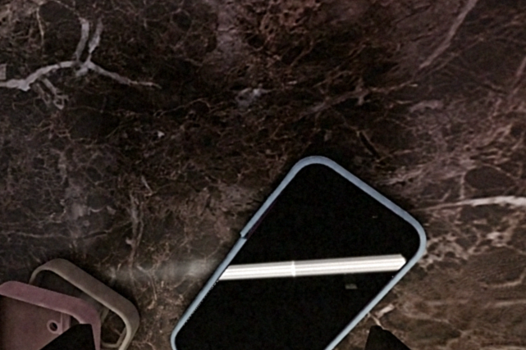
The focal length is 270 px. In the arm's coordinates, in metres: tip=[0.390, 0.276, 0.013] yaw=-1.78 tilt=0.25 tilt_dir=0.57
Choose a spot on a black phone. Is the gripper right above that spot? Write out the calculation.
Black phone: pixel (307, 258)
Where the gripper would land: (258, 253)
Error right in the picture ≈ 0.025 m
Error up in the picture ≈ 0.000 m
Picture right, in the arm's axes = (cos(yaw), sin(yaw)) = (cos(-1.78), sin(-1.78)) = (-0.208, -0.978)
Picture up, in the arm's axes = (-sin(yaw), cos(yaw)) = (0.978, -0.208)
Move = error right × picture right + error up × picture up = 0.025 × (-0.208, -0.978) + 0.000 × (0.978, -0.208) = (-0.005, -0.024) m
Target = tip + move = (0.390, 0.276) + (-0.005, -0.024) = (0.385, 0.252) m
Distance to move = √((-0.005)² + (-0.024)²) = 0.025 m
Lined up (within 0.02 m)? 0.025 ≥ 0.02, so no
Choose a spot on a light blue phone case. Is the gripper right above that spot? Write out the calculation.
Light blue phone case: pixel (413, 220)
Where the gripper would land: (258, 253)
Error right in the picture ≈ 0.074 m
Error up in the picture ≈ 0.027 m
Picture right, in the arm's axes = (cos(yaw), sin(yaw)) = (cos(-1.78), sin(-1.78)) = (-0.208, -0.978)
Picture up, in the arm's axes = (-sin(yaw), cos(yaw)) = (0.978, -0.208)
Move = error right × picture right + error up × picture up = 0.074 × (-0.208, -0.978) + 0.027 × (0.978, -0.208) = (0.011, -0.078) m
Target = tip + move = (0.390, 0.276) + (0.011, -0.078) = (0.401, 0.198) m
Distance to move = √(0.011² + (-0.078)²) = 0.079 m
Lined up (within 0.02 m)? 0.079 ≥ 0.02, so no
